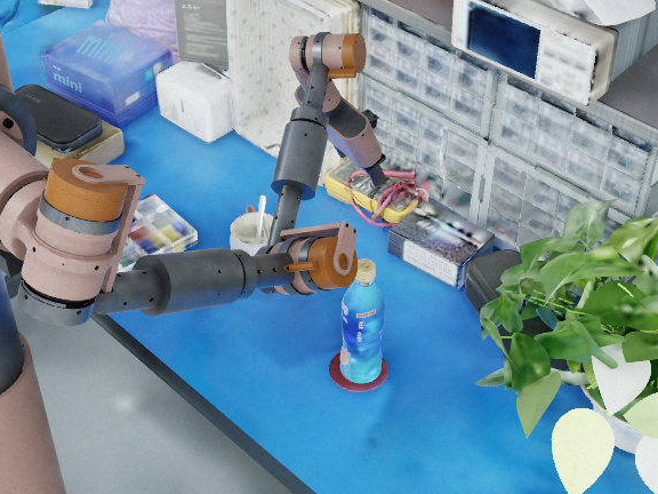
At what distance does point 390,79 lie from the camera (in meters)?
1.829

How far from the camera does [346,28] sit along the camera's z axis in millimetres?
1770

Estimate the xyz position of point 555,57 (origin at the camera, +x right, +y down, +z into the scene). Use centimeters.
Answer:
(27.3, -22.8, 132.6)

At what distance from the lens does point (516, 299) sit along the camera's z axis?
146.1cm

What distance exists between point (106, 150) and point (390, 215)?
1.770 feet

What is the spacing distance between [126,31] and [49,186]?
3.975ft

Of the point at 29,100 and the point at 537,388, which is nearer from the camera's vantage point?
the point at 537,388

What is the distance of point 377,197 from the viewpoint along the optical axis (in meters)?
1.866

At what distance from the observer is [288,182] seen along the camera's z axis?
1410 mm

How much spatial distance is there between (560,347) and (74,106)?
1.053m

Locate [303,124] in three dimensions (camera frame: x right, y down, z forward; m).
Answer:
(-0.034, -0.161, 1.433)

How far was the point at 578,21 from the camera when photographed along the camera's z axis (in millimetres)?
1314

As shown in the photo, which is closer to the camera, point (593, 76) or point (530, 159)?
point (593, 76)

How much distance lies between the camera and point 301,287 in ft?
4.389

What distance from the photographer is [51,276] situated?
40.32 inches

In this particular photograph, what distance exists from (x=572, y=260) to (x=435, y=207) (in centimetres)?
43.6

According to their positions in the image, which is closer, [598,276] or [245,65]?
[598,276]
